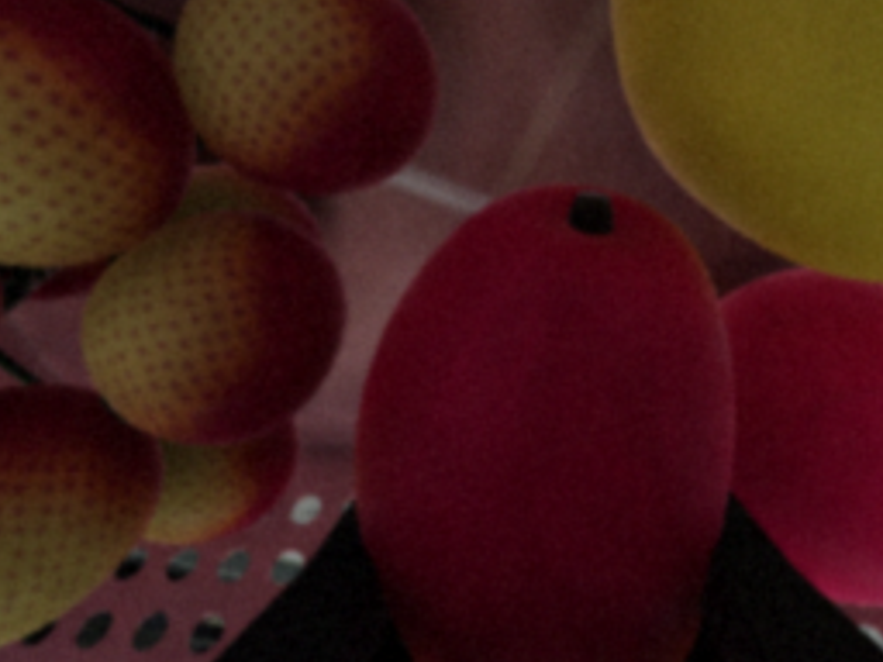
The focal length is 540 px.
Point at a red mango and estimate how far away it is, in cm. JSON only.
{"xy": [557, 380], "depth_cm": 4.7}
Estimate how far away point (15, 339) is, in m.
0.15
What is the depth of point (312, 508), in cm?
20.6
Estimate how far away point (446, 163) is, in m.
0.12
